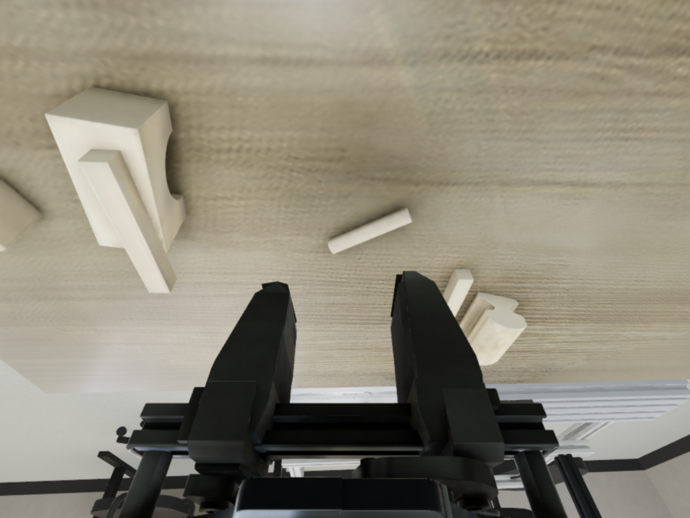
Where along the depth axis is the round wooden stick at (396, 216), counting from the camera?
175 mm

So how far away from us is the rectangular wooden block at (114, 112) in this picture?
120 mm

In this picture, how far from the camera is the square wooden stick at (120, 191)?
120 mm

